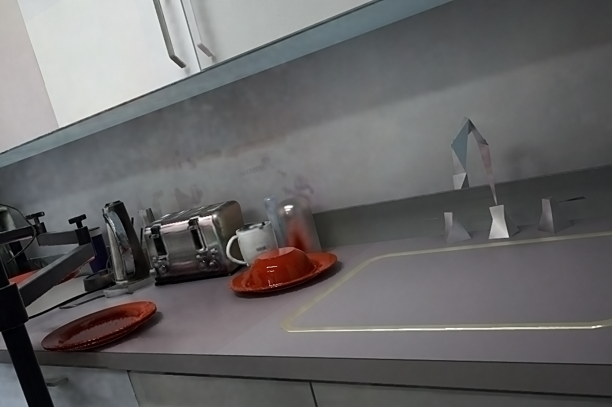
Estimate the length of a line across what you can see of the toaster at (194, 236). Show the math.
True size ≈ 21.5 cm
Opposite edges: (190, 208), (201, 280)
Apparent size = √((201 - 190)² + (280 - 208)²) = 73 px
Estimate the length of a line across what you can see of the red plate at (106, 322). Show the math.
True size ≈ 25.7 cm
Opposite edges: (41, 344), (155, 306)
Apparent size = √((155 - 41)² + (344 - 306)²) = 120 px
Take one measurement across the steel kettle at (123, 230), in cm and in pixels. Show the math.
True size ≈ 24.5 cm
Opposite edges: (118, 200), (134, 282)
Apparent size = √((134 - 118)² + (282 - 200)²) = 84 px
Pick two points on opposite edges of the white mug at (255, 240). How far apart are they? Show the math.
True size ≈ 13.7 cm
Opposite edges: (230, 259), (272, 228)
Apparent size = √((272 - 230)² + (259 - 228)²) = 52 px
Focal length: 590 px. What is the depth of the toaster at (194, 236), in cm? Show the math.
Depth = focal length · true size / apparent size = 590 · 21.5 / 73 = 173.8 cm
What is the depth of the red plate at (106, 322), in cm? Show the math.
Depth = focal length · true size / apparent size = 590 · 25.7 / 120 = 126.4 cm
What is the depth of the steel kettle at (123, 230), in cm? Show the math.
Depth = focal length · true size / apparent size = 590 · 24.5 / 84 = 172.1 cm
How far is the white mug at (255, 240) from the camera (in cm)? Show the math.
Depth = focal length · true size / apparent size = 590 · 13.7 / 52 = 155.4 cm
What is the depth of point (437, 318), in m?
0.882
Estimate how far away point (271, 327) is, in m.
1.049
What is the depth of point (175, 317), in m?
1.301
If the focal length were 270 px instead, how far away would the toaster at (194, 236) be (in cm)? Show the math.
Depth = focal length · true size / apparent size = 270 · 21.5 / 73 = 79.5 cm
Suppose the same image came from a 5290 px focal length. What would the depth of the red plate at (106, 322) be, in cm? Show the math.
Depth = focal length · true size / apparent size = 5290 · 25.7 / 120 = 1132.9 cm
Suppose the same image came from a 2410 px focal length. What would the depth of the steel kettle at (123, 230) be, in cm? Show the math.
Depth = focal length · true size / apparent size = 2410 · 24.5 / 84 = 702.9 cm
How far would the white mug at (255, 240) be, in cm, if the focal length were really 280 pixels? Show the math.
Depth = focal length · true size / apparent size = 280 · 13.7 / 52 = 73.8 cm
